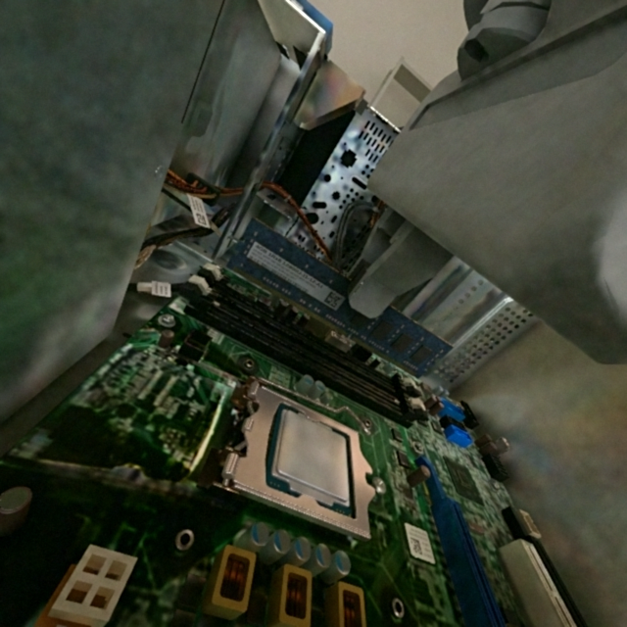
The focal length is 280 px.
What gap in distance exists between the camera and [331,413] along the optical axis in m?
0.151

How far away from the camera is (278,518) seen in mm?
96

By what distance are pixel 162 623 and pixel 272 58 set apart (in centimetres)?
33.5

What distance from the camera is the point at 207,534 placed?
0.268ft

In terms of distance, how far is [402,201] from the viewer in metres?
0.115

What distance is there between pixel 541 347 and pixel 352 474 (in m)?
0.198

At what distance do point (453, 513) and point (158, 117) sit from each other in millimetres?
183

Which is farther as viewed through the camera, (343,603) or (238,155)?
(238,155)

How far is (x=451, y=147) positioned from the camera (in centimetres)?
9.8

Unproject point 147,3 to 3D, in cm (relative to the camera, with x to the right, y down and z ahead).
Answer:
(-3.0, -5.5, 5.0)

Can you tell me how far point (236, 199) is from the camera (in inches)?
12.75

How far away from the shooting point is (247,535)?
0.081 meters

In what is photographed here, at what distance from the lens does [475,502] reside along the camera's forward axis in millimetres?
163

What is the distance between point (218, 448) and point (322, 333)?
0.116 m

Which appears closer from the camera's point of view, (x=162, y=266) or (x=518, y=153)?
(x=518, y=153)

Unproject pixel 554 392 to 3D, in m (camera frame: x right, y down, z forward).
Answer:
(0.170, 0.055, 0.199)

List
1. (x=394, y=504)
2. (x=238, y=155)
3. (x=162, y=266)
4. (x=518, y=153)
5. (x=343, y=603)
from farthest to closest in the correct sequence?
(x=238, y=155)
(x=162, y=266)
(x=394, y=504)
(x=343, y=603)
(x=518, y=153)
